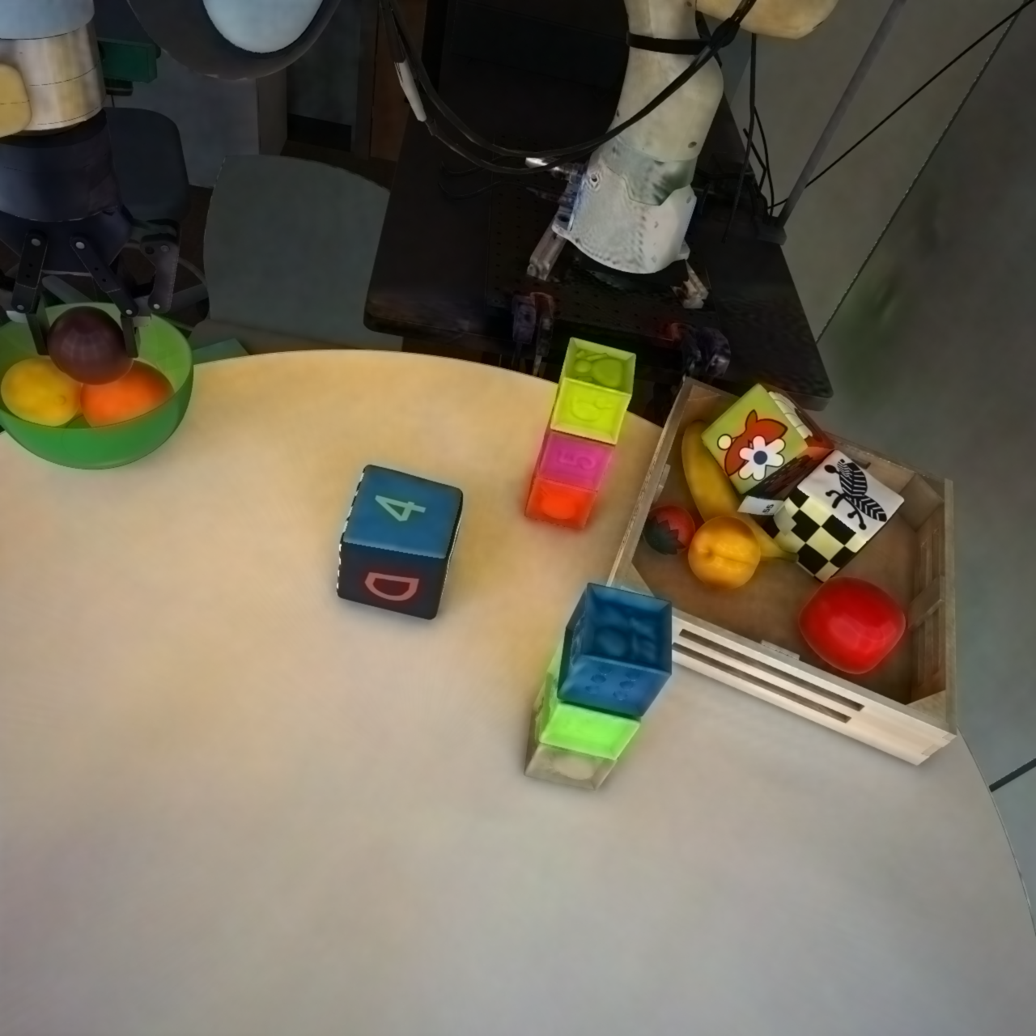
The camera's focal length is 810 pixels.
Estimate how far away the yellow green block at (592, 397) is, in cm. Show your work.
Physical size ≈ 7.5 cm
Edge pixels: (583, 436), (606, 345)
Size in the image = √((606 − 583)² + (436 − 345)²) = 94 px
Distance = focal length × physical size ÷ size in the image = 810 × 7.5 ÷ 94 = 64.6 cm
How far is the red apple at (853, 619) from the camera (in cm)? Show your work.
Physical size ≈ 7.3 cm
Edge pixels: (822, 658), (879, 588)
Size in the image = √((879 − 822)² + (658 − 588)²) = 90 px
Distance = focal length × physical size ÷ size in the image = 810 × 7.3 ÷ 90 = 65.7 cm
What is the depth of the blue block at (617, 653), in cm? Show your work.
Physical size ≈ 7.4 cm
Edge pixels: (606, 708), (631, 592)
Size in the image = √((631 − 606)² + (708 − 592)²) = 119 px
Distance = focal length × physical size ÷ size in the image = 810 × 7.4 ÷ 119 = 50.4 cm
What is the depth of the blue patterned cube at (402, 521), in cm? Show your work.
Physical size ≈ 10.7 cm
Edge pixels: (380, 608), (415, 475)
Size in the image = √((415 − 380)² + (608 − 475)²) = 138 px
Distance = focal length × physical size ÷ size in the image = 810 × 10.7 ÷ 138 = 62.8 cm
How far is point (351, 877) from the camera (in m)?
0.51
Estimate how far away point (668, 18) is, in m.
0.84
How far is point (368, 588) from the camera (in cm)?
61.8
